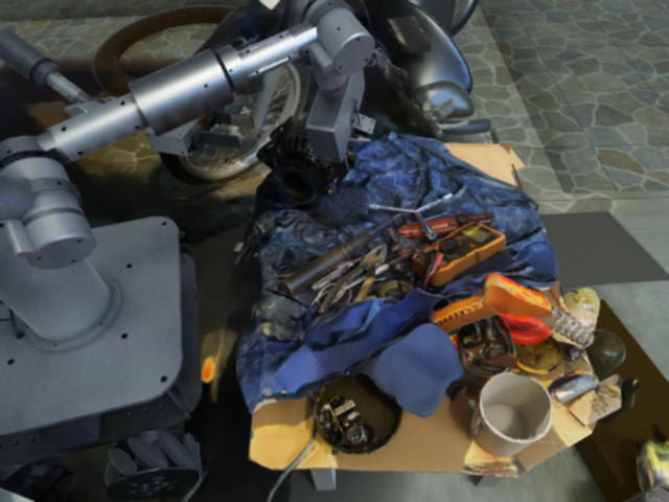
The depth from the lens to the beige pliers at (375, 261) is 31 inches.
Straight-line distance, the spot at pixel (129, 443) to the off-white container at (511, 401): 28 inches.
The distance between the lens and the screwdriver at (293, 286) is 29 inches.
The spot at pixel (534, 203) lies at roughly 34 inches from the camera.
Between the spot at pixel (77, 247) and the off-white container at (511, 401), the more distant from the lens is the off-white container at (511, 401).
